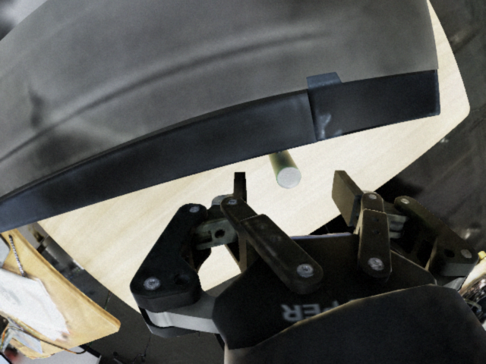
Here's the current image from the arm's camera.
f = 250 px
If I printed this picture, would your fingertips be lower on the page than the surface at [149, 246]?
Nope.

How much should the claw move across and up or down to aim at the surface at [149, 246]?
Shift 21.5 cm left and 24.0 cm down.

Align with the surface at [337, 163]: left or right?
It's right for the surface at [337, 163].

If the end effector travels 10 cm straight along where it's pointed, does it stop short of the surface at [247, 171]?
Yep.

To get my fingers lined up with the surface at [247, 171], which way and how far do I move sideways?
I'd say 2.4 cm left.

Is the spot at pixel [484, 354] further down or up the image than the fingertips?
In the image, the spot at pixel [484, 354] appears further down.

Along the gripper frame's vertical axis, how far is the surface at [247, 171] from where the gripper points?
Go 8.2 cm down.

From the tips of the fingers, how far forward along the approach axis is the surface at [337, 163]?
21.5 cm forward.

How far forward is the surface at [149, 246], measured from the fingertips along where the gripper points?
Still 21.0 cm.

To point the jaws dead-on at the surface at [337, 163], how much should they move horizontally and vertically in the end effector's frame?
It's 12.7 cm right and 6.8 cm down.

